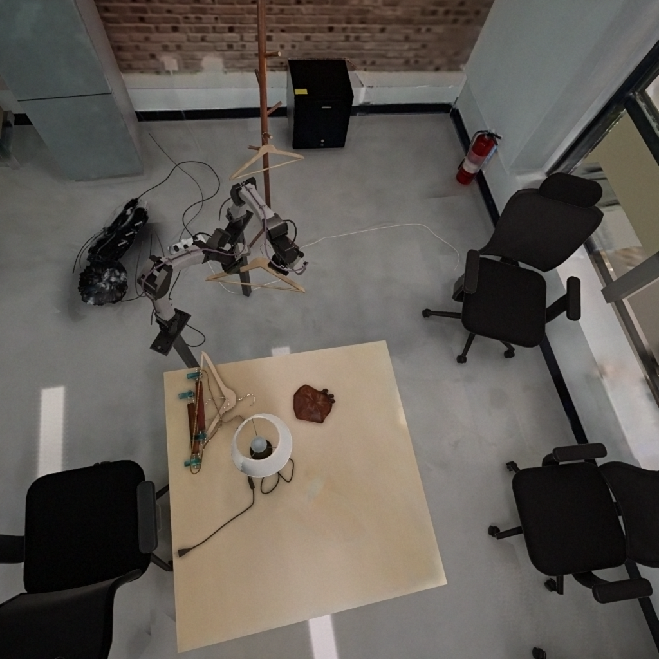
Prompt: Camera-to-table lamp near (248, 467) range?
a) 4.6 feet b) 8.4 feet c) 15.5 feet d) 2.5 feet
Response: a

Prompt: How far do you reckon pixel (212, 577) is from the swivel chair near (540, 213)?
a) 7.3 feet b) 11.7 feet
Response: a

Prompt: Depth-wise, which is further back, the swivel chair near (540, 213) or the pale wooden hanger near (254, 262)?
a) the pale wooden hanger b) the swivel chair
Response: b

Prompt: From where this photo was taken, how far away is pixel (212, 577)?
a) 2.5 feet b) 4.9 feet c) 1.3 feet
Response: b

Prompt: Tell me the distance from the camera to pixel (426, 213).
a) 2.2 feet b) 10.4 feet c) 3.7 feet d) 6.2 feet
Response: b

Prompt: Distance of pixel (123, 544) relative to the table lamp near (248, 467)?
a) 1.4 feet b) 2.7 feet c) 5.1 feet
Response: b

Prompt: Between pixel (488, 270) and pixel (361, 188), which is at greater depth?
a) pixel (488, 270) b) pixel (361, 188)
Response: b

